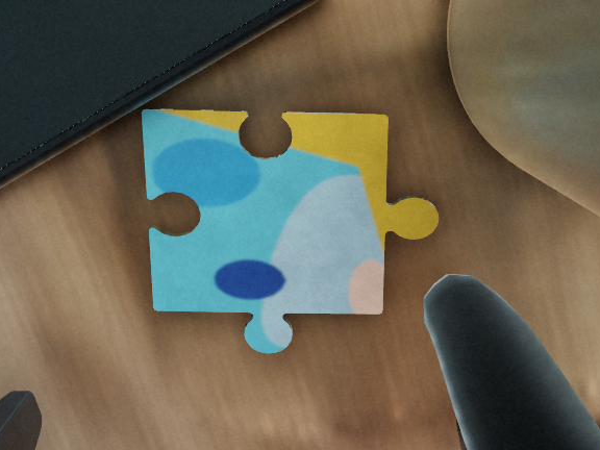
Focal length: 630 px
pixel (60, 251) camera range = 0.16 m
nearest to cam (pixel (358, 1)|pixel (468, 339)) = pixel (468, 339)
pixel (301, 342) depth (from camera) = 0.17 m
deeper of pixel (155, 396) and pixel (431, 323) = pixel (155, 396)
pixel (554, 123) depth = 0.08 m
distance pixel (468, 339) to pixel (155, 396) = 0.12 m
